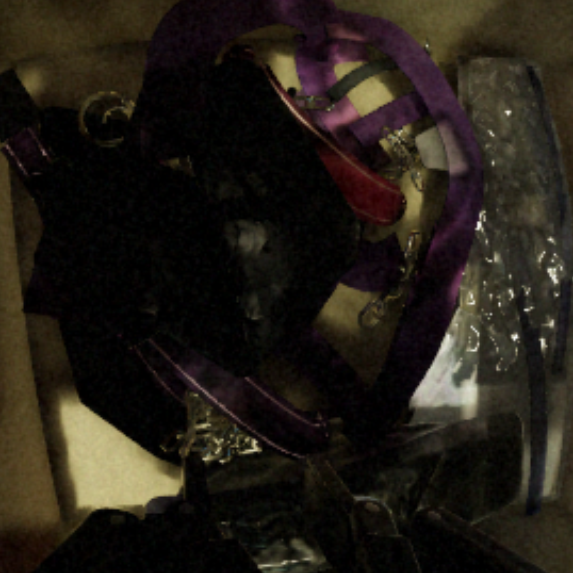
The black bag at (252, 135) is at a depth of 0.179 metres.
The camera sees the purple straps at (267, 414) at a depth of 0.202 metres.
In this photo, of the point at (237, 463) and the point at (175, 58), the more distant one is the point at (237, 463).
